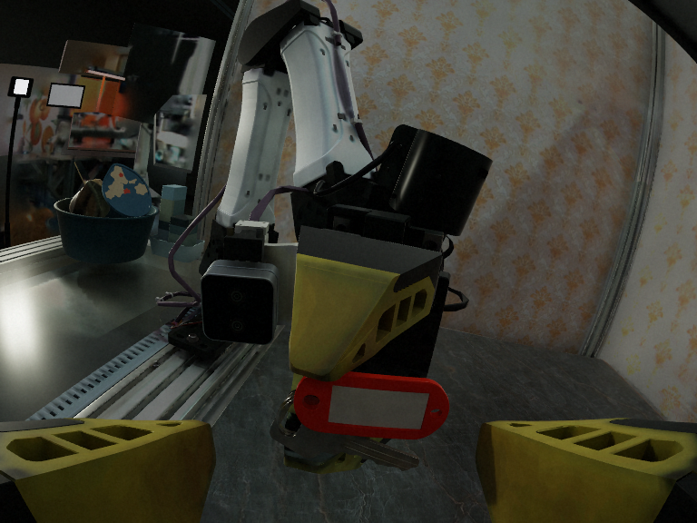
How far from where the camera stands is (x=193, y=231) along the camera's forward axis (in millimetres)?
730

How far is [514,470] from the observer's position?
0.061 meters

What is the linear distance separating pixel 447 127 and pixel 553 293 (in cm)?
44.4

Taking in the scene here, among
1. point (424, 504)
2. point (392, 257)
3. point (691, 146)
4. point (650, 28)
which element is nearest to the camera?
point (392, 257)

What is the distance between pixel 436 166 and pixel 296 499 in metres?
0.270

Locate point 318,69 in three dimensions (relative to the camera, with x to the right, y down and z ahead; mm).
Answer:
(-28, -179, 294)

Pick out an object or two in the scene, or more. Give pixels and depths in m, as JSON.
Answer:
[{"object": "red key tag", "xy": [399, 419], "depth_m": 0.100}, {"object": "teal basin", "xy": [80, 240], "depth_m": 0.537}, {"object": "silver key", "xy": [366, 448], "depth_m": 0.104}, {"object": "tall rectangular block", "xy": [176, 207], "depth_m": 0.705}]

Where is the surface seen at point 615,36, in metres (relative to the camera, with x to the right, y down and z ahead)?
(0.658, -0.553, 0.563)

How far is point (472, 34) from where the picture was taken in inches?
24.68

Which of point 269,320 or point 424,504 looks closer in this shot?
point 269,320

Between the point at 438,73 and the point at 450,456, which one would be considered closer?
the point at 450,456

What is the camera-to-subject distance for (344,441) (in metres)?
0.104

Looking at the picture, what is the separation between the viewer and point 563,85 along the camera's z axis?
0.616 metres

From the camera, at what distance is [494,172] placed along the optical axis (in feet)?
2.237

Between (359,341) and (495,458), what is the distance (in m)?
0.050

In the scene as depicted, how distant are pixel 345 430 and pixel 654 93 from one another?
3.260ft

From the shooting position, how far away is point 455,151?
0.674ft

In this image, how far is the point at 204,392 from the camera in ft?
1.109
